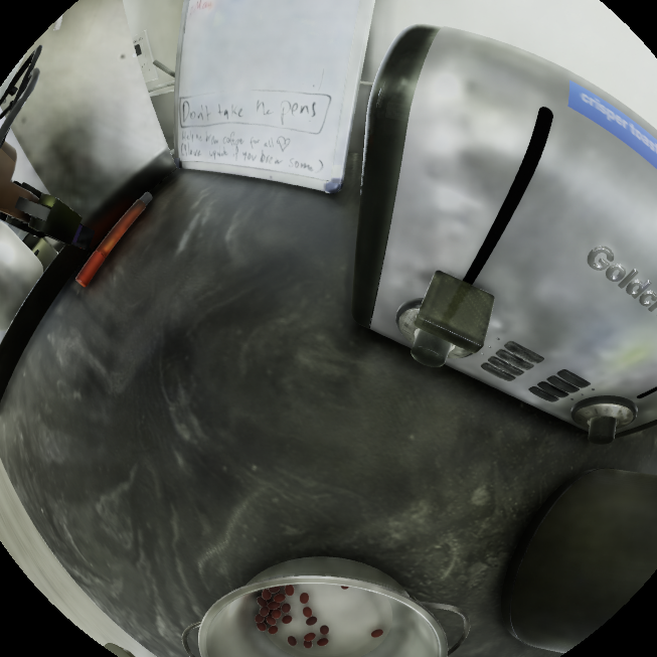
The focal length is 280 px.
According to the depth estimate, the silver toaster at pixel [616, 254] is 5.8 cm from the camera.
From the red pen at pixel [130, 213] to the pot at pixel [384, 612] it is 46.3 cm.
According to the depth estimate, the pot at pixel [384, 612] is 11.1 cm from the camera.
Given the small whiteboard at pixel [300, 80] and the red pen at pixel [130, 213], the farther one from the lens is the red pen.
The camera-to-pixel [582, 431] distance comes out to 15.6 cm.
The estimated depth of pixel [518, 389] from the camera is 15.6 cm.
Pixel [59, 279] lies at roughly 23.0 cm from the camera.
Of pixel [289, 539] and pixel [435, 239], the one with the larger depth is pixel [289, 539].
